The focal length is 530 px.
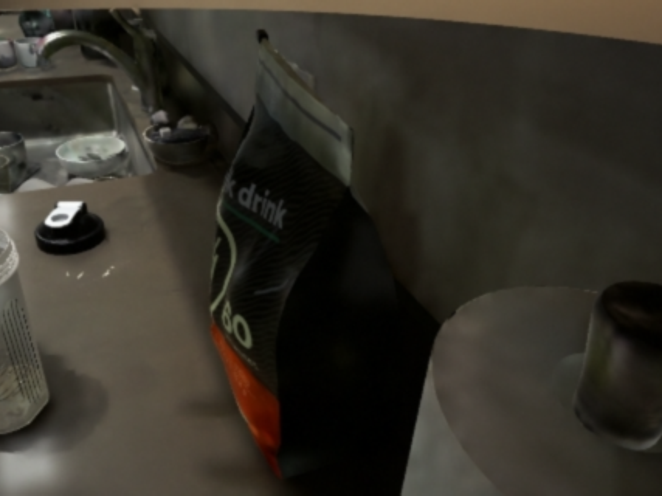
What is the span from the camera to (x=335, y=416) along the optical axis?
486 millimetres

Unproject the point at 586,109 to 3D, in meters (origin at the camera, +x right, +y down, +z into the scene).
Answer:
(0.155, -0.084, 0.330)

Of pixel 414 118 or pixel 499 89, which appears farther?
pixel 414 118

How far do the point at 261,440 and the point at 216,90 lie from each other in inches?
32.22

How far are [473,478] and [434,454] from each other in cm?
2.2

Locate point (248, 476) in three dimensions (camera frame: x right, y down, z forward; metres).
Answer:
(-0.074, 0.206, 0.478)

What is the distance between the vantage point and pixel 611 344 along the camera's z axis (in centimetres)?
15.3

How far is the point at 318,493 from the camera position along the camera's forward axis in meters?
0.470

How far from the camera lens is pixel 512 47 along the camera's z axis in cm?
37.3

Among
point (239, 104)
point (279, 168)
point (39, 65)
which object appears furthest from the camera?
point (39, 65)

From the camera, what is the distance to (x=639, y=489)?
0.150 m

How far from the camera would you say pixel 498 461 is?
0.507ft

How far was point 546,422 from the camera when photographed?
16.8cm

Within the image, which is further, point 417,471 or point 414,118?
point 414,118

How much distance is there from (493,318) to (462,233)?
10.18 inches

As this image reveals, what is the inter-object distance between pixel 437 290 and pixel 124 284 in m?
0.422

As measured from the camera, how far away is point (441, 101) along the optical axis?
17.83 inches
